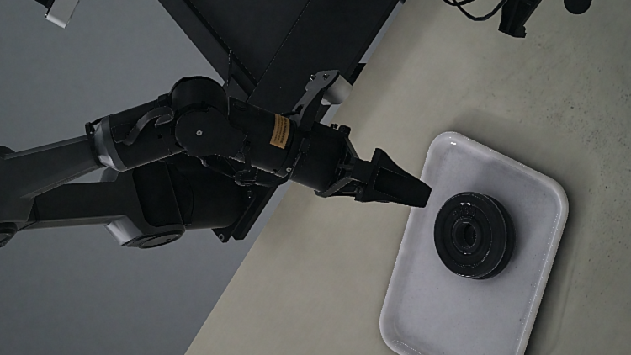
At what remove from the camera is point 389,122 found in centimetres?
211.2

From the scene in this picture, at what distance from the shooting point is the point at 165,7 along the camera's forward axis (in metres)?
2.330

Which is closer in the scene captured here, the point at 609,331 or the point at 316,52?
the point at 609,331

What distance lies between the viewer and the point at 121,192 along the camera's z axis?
2.076 metres

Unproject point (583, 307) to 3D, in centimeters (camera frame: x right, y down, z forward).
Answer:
(28.1, 13.6, 194.1)

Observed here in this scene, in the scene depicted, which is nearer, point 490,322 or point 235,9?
point 490,322

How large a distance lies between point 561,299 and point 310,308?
1.190 feet

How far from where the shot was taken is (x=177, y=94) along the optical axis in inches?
71.94

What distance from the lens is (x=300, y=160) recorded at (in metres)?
1.834

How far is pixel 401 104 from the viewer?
6.888ft

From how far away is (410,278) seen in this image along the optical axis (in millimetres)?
2094

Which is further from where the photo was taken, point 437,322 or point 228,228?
point 228,228

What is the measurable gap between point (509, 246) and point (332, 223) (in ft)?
0.888

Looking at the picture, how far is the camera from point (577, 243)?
1.943 meters

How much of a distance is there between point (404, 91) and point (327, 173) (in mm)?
284

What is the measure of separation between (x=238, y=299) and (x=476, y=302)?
373mm

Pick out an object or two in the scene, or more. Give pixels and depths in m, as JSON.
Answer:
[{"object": "black weight plate", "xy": [493, 248], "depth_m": 1.977}]

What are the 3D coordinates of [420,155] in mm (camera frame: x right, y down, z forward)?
(118, -25, 2084)
